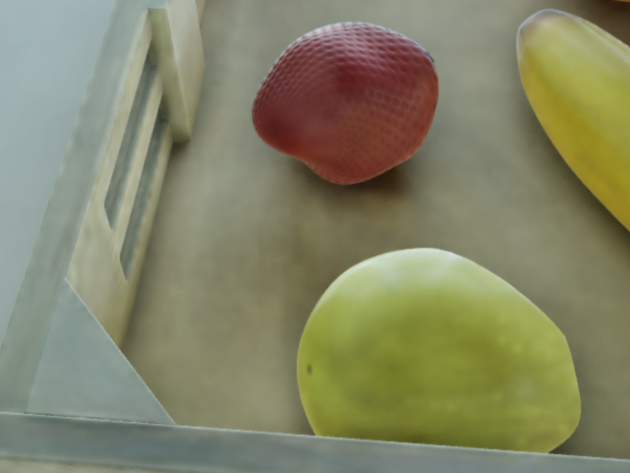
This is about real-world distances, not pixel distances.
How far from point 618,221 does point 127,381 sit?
14.5cm

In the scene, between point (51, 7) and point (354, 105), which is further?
point (51, 7)

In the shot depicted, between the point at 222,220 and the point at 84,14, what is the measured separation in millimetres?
109

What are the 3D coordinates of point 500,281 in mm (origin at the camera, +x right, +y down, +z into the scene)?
(39, 9, 204)

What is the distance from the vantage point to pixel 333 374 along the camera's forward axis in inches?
7.64

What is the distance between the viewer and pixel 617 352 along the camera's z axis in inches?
9.36

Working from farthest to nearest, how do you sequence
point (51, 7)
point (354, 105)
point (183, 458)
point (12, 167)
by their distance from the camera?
point (51, 7) → point (12, 167) → point (354, 105) → point (183, 458)

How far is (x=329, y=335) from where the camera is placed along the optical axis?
198 mm

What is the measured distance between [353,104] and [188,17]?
61 mm

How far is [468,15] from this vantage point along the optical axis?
0.314 m

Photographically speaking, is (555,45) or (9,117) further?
(9,117)

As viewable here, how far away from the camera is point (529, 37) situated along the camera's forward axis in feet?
0.897

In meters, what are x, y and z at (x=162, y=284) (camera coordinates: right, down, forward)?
(-0.040, 0.013, 0.253)

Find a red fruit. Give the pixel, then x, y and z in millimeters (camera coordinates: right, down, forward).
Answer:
[386, 106], at (18, -32, 245)

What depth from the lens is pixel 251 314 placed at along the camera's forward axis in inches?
9.72

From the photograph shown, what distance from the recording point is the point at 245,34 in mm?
311

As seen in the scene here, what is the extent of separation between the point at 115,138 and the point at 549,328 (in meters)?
0.105

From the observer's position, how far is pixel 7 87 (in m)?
0.308
